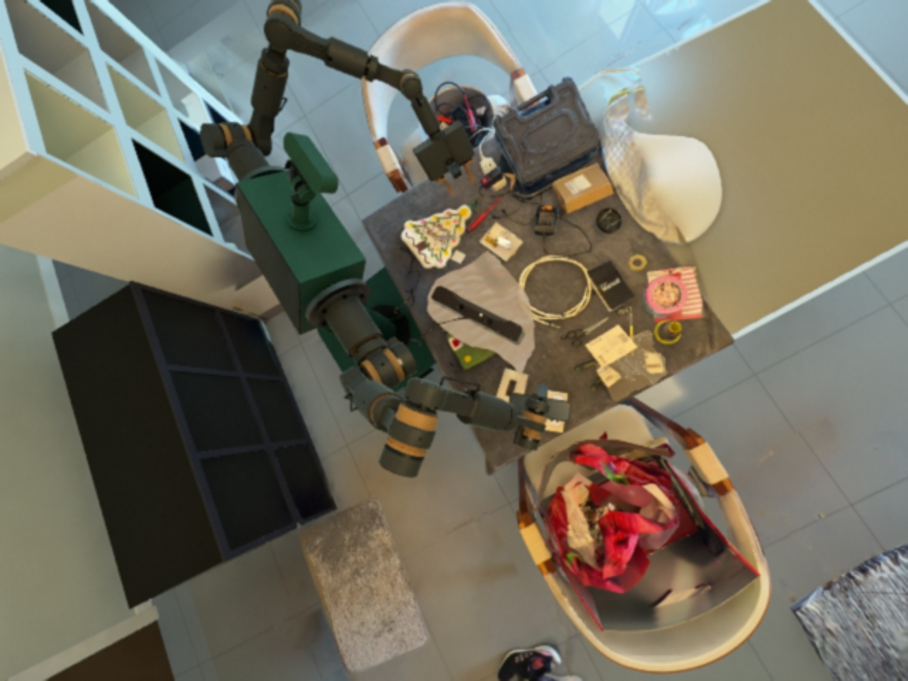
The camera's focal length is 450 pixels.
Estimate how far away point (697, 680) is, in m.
1.770
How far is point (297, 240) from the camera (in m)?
1.042
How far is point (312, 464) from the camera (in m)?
2.104
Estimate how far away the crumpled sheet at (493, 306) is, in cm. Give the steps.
Actual size ≈ 33.5 cm
Endpoints: (441, 276), (533, 330)
Size in the image = √((533 - 441)² + (330 - 276)²) = 107 px
Depth = focal length × actual size / size in the image = 450 × 33.5 / 107 = 140.9 cm
